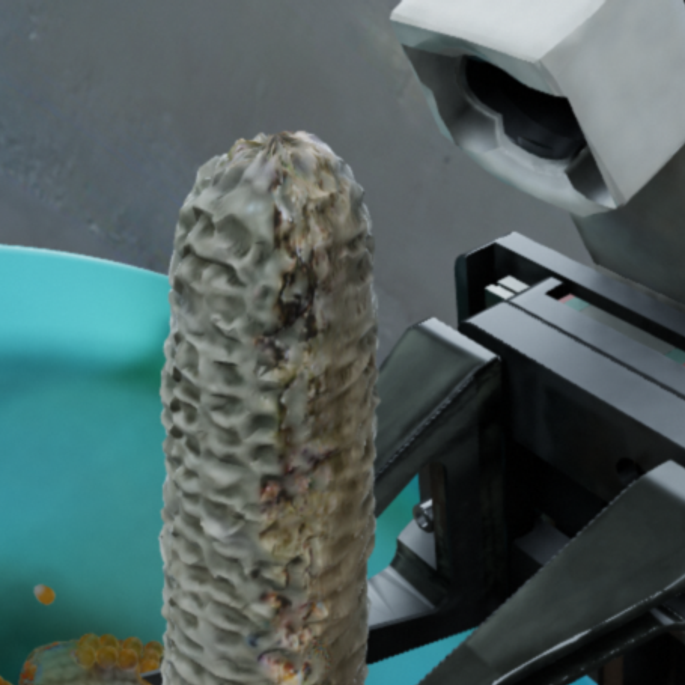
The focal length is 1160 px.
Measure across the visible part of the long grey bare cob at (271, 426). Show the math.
Real size ≈ 2.6 cm
Endpoints: (164, 426), (375, 426)
Apparent size = 375 - 164 = 211 px
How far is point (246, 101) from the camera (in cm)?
65.5
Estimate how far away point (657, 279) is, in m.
0.19
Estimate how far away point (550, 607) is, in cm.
16.0
